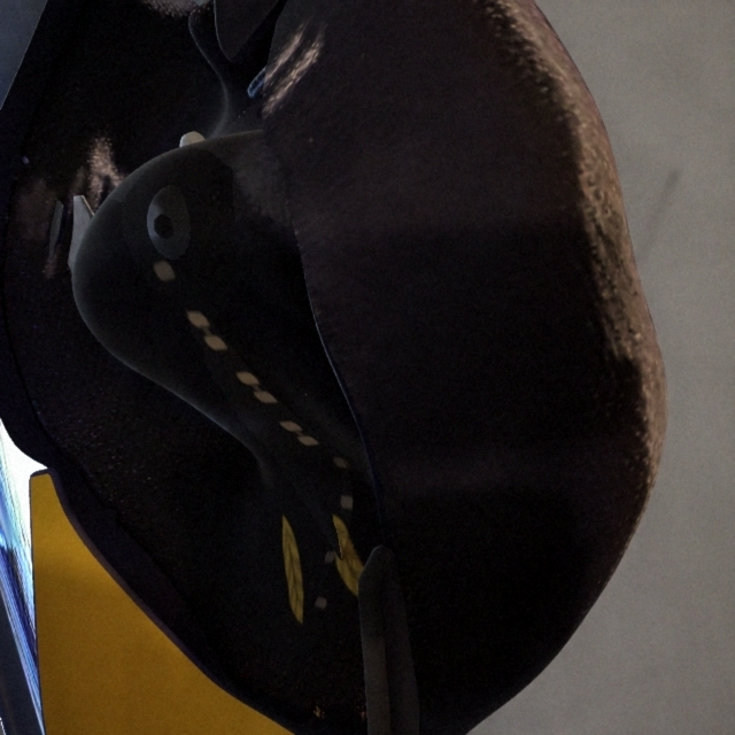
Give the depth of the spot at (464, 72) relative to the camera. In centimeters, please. 12.4 cm.
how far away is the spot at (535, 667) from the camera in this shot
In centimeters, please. 13.8 cm.
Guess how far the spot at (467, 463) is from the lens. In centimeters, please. 11.5 cm.
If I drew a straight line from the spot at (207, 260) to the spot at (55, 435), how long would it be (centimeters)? 12.1 cm.
